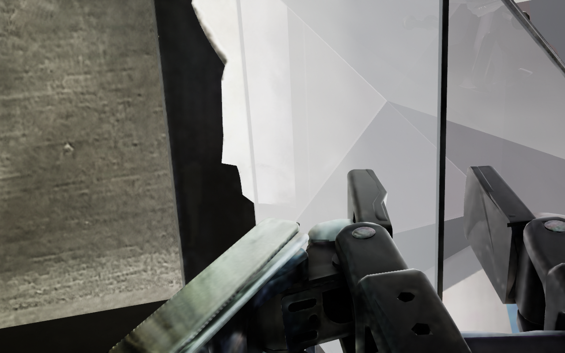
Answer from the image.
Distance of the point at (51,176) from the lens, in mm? About 723 mm from the camera.
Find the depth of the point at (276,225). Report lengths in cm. Maybe 12.3 cm.
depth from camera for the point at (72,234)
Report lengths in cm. About 75.2 cm.
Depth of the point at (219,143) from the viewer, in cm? 66.4 cm.
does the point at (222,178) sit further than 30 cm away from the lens Yes
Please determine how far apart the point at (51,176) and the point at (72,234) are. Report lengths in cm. About 8.1 cm apart.
